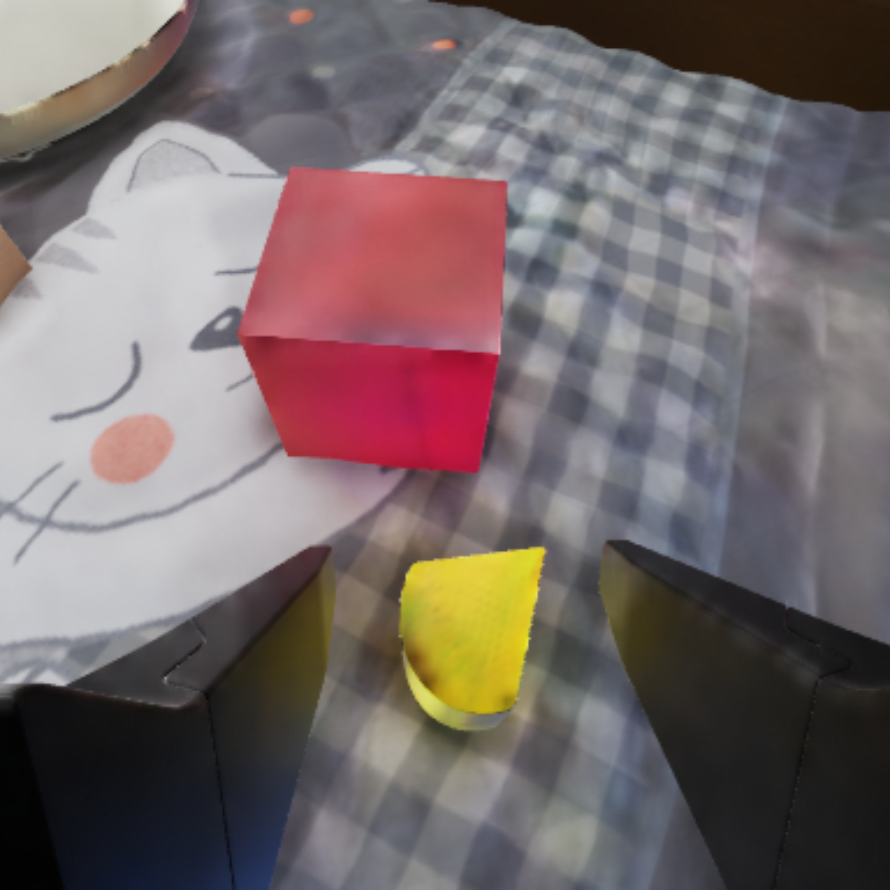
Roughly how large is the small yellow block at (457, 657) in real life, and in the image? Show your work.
Physical size ≈ 3.4 cm
Endpoints: (445, 724), (476, 556)
Size in pixels = sqrt((476 - 445)^2 + (724 - 556)^2) = 171 px
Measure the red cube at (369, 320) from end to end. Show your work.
Physical size ≈ 6.8 cm
Endpoints: (360, 463), (379, 171)
Size in pixels = sqrt((379 - 360)^2 + (463 - 171)^2) = 293 px
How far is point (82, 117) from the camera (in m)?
0.21
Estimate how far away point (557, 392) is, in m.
0.17
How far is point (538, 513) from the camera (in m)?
0.15
